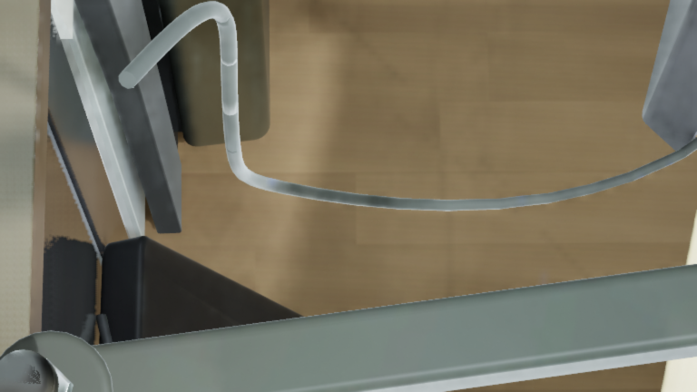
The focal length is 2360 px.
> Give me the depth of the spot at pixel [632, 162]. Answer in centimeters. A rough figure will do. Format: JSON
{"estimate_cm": 203}
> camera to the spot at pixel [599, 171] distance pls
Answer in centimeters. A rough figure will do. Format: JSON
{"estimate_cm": 203}
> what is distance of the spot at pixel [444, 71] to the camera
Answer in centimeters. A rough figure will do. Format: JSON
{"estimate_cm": 206}
